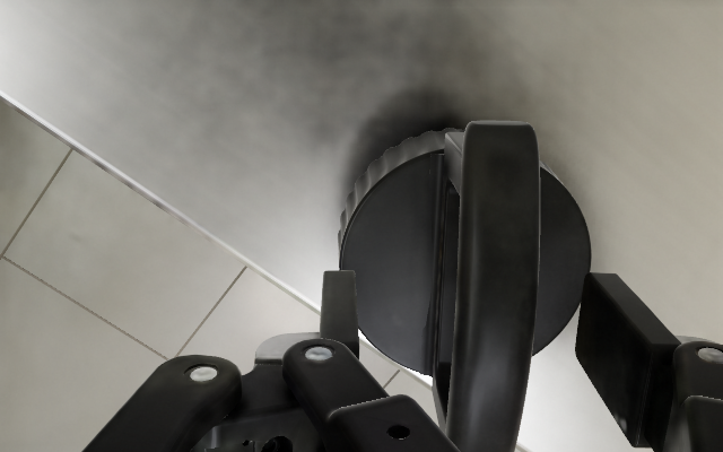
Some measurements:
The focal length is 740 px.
Question: What is the up/down distance the TCP must travel in the tool frame to align with pixel (258, 156)?
Answer: Should be 2.4 cm up.

Question: Distance from the end of the fingers to pixel (627, 219), please.
Answer: Close to 7.2 cm.

Question: Does the direction the gripper faces take it within 3 cm of pixel (315, 110)?
Answer: no

Question: Is the gripper currently to the right of pixel (258, 156), so that it must move left?
Answer: yes

